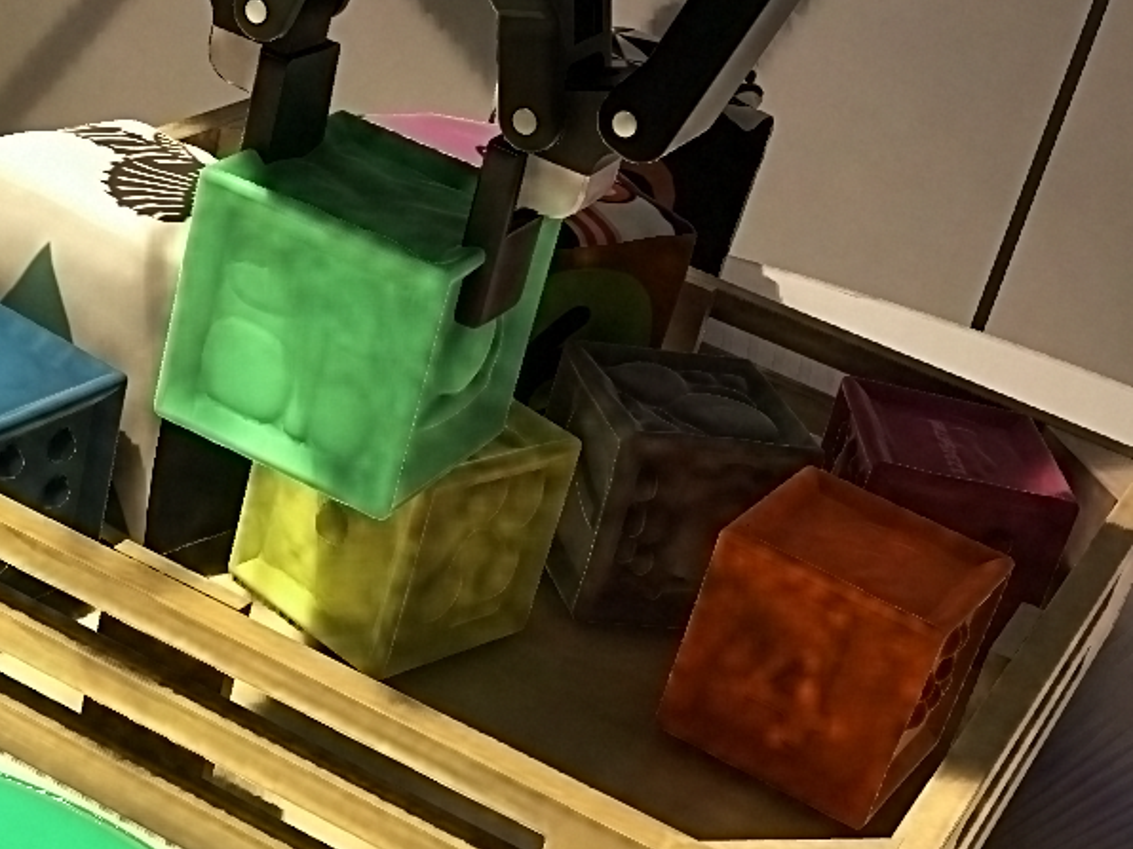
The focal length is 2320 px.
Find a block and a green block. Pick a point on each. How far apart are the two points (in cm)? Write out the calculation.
Block: at (806, 582), depth ≈ 51.1 cm
Green block: at (335, 323), depth ≈ 43.5 cm
Offset across the image ≈ 11.4 cm
Depth offset = 51.1 - 43.5 = 7.6 cm
Straight-line distance = √(offset across the image² + depth offset²) = √(11.4² + 7.6²) = 13.7 cm
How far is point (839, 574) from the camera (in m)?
0.519
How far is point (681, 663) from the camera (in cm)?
53.3
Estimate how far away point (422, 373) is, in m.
0.427
